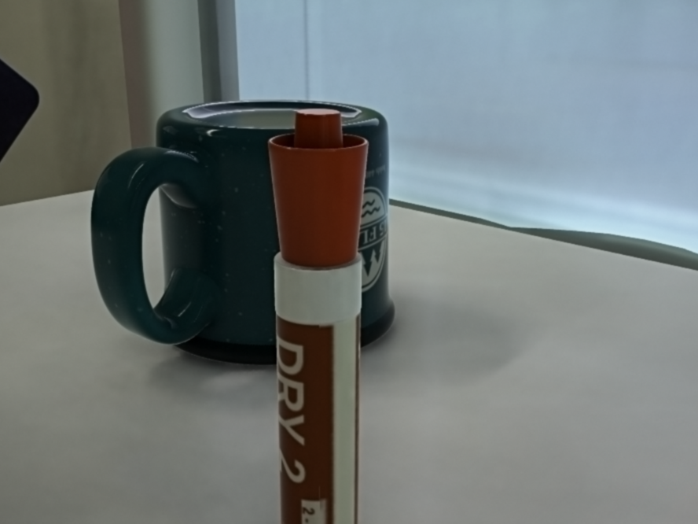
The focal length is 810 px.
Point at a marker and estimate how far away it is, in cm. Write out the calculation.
Position in the image: (321, 439)
Edges: (277, 387), (359, 387)
Span in the image = 359 − 277 = 82 px
Actual span ≈ 1.7 cm
Distance = focal length × actual span ÷ span in the image = 810 × 1.7 ÷ 82 = 16.8 cm
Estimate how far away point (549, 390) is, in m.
0.31
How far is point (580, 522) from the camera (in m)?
0.23
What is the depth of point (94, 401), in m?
0.29
